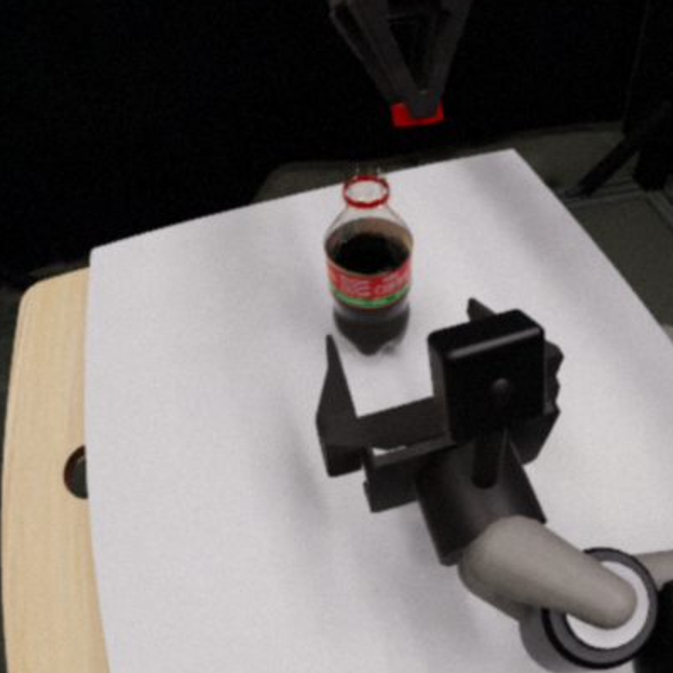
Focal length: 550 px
[request] For the spot at (x=413, y=142) and the spot at (x=357, y=602), how much farther from the camera is the first? Use mm. Use a full sentence.
[reply] The depth of the spot at (x=413, y=142) exceeds that of the spot at (x=357, y=602) by 1309 mm.
[request] For the spot at (x=173, y=98) and the spot at (x=39, y=592), how much farther from the camera is the first? Use mm. Use a full sentence.
[reply] The depth of the spot at (x=173, y=98) exceeds that of the spot at (x=39, y=592) by 780 mm.
[request] For the spot at (x=318, y=151) and the spot at (x=567, y=536), how much farther from the camera is the first? Use mm. Use a full sentence.
[reply] The depth of the spot at (x=318, y=151) exceeds that of the spot at (x=567, y=536) by 1304 mm.
[request] Range to the spot at (x=5, y=545)? Use mm. Use a full sentence.
[reply] Relative to the camera, the spot at (x=5, y=545) sits at a depth of 377 mm.
[request] Any idea how far the spot at (x=567, y=536) is from the spot at (x=413, y=142)? Use mm. Use a full sentence.
[reply] As the crow flies, the spot at (x=567, y=536) to the spot at (x=413, y=142) is 1494 mm.
